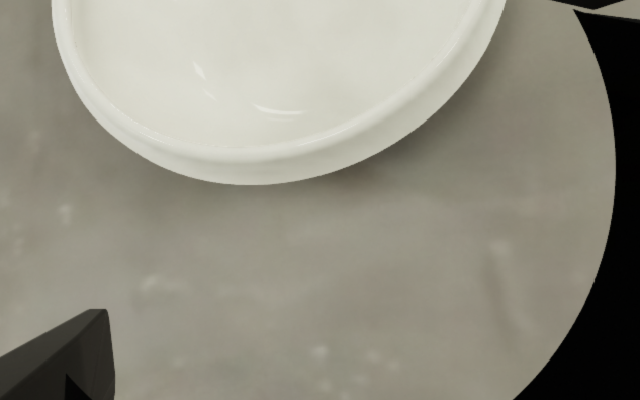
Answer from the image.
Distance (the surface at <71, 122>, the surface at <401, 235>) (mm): 114
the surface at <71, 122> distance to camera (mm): 291
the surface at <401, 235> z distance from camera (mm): 253
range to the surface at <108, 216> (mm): 276
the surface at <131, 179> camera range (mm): 279
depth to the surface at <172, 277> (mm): 264
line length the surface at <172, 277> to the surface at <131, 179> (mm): 35
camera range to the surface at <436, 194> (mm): 255
